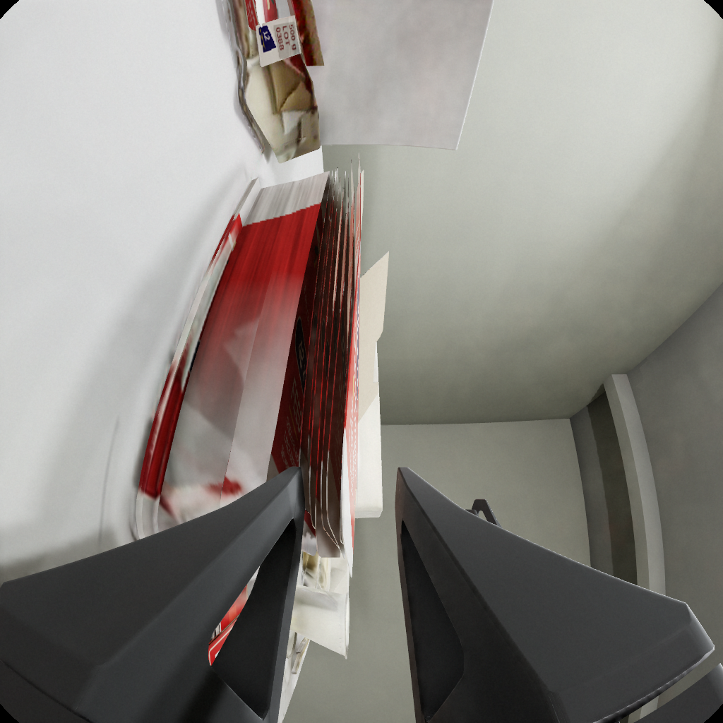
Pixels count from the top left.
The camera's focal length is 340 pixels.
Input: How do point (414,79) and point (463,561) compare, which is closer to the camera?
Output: point (463,561)
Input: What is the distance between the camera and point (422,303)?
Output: 186.2 centimetres
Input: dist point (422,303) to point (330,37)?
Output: 170.2 centimetres
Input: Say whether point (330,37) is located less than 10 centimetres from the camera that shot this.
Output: no
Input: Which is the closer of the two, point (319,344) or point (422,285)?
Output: point (319,344)
